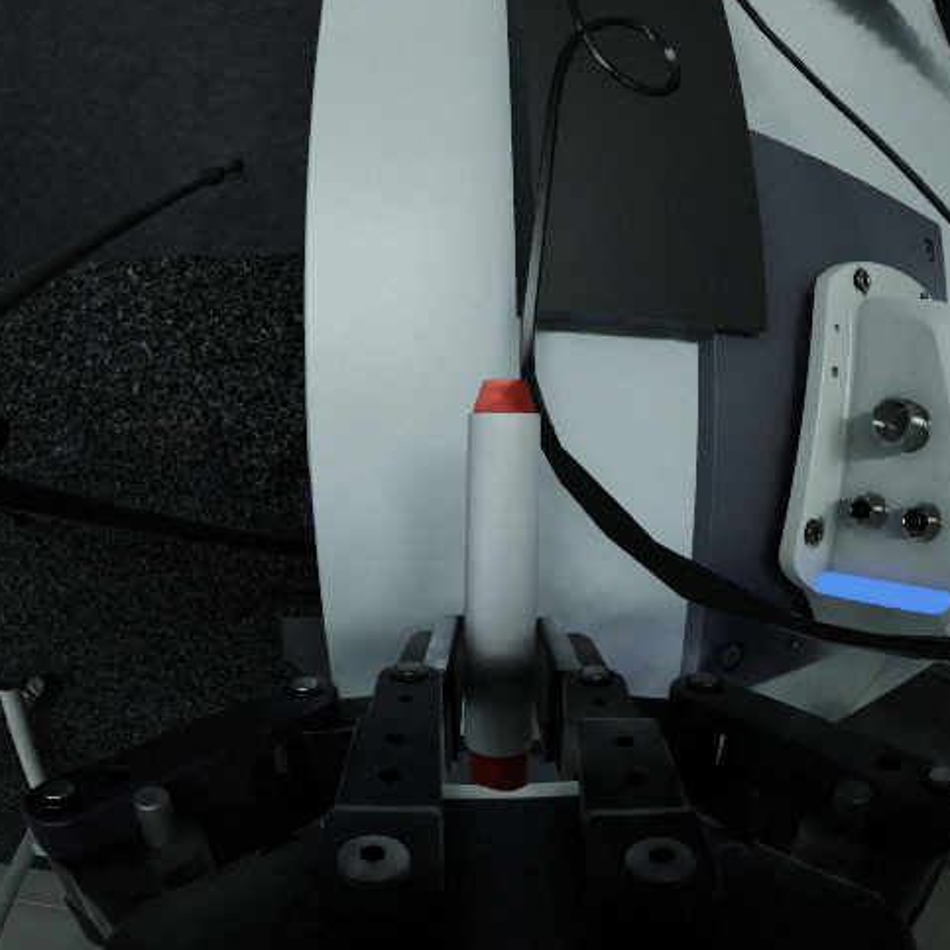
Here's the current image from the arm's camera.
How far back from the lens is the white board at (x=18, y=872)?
52.9 cm
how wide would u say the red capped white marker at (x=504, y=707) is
1.8 cm
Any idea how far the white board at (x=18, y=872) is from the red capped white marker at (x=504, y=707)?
102.2 cm
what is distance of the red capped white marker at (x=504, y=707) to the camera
13.3 cm
